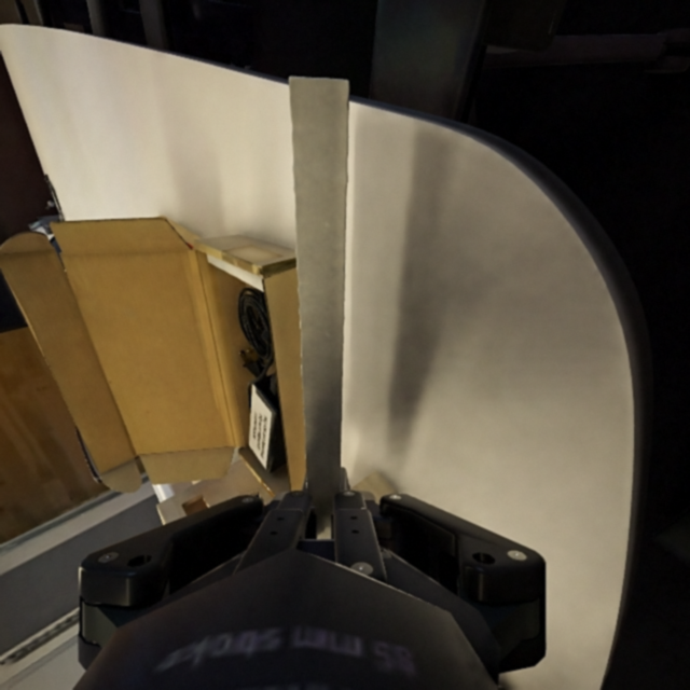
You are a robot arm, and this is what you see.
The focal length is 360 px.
> Okay, the point at x=364, y=376 versus the point at x=259, y=312: which one's closer to the camera?
The point at x=364, y=376
> Along the optical axis, what's the offset from the point at x=309, y=402 to the point at x=364, y=40? No need to be exact.
37cm
> Is the point at x=477, y=12 less than 50cm from the camera?
Yes
> How far does the camera sit from the point at x=601, y=381? No need to be exact.
15cm
> Depth estimate for the point at x=568, y=366, please. No need to be exact.
16cm
